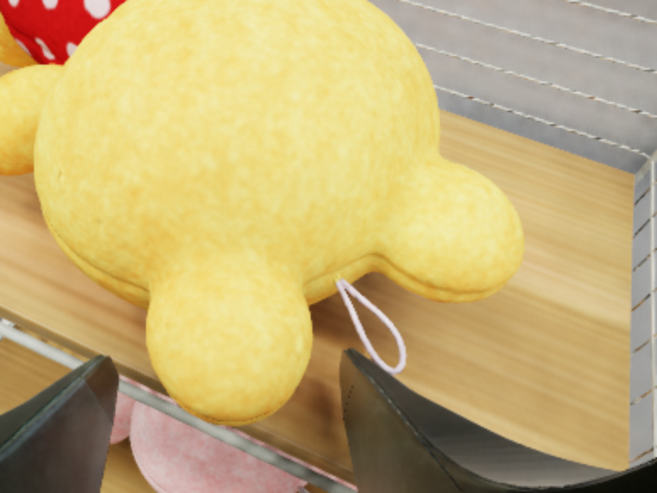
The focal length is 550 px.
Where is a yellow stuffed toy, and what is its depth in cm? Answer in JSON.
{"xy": [172, 164], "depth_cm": 11.1}
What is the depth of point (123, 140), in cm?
11.3
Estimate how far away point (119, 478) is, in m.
0.305
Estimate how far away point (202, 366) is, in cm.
10.6
